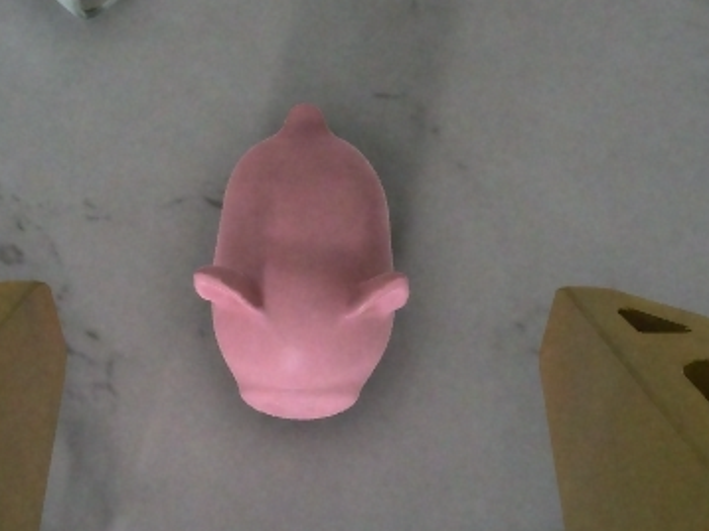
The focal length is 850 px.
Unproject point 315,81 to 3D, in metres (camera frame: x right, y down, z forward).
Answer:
(-0.008, -0.037, 0.173)

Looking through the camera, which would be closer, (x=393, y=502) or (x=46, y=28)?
(x=393, y=502)

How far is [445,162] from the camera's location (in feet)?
0.55

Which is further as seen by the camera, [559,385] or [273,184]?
[273,184]

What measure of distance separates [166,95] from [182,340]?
2.03 inches

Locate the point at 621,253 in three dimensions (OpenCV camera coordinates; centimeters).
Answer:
(5.0, -0.2, 16.2)

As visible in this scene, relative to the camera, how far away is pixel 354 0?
0.18m

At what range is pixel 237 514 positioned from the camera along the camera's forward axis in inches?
5.59

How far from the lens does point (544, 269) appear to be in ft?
0.53

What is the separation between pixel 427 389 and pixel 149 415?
1.93 inches

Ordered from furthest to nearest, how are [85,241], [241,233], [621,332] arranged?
[85,241] → [241,233] → [621,332]

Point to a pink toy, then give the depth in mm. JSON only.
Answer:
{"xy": [289, 214], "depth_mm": 132}

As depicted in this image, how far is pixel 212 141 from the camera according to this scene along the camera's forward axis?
167mm

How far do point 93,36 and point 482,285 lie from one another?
9.5 centimetres

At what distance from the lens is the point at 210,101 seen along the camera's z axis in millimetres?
170

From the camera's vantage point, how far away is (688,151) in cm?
17.1

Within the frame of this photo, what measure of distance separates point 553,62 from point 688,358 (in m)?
0.11

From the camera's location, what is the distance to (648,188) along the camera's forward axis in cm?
16.7
